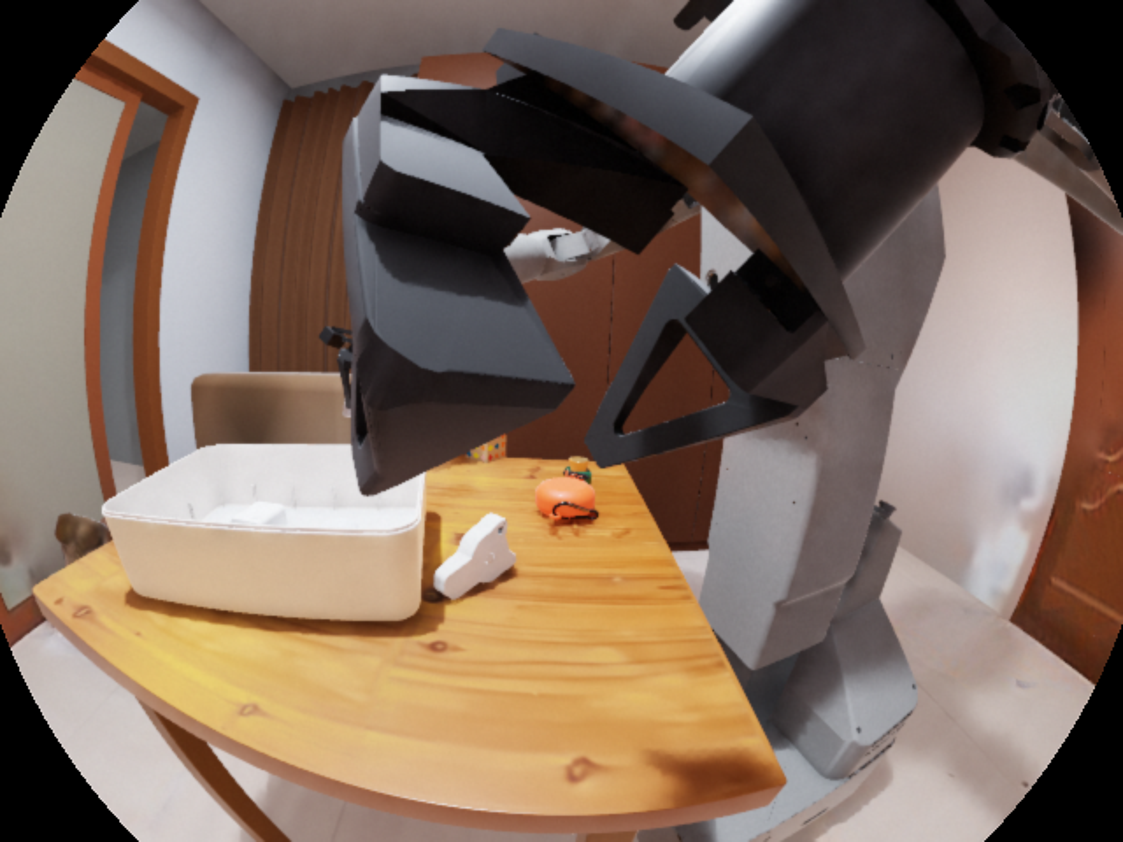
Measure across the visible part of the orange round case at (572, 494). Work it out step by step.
Actual size: about 7.6 cm
Opposite edges: (535, 493), (594, 496)
Size in pixels = sqrt((594 - 535)^2 + (496 - 493)^2) = 59 px
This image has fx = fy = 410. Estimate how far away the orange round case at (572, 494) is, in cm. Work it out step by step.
Distance from the camera = focal length * actual size / size in pixels = 410 * 7.6 / 59 = 52.8 cm
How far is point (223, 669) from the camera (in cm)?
18.3
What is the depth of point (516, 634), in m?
0.291
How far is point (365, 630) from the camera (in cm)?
26.9
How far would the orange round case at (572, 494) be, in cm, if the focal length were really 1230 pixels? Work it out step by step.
Distance from the camera = focal length * actual size / size in pixels = 1230 * 7.6 / 59 = 158.4 cm
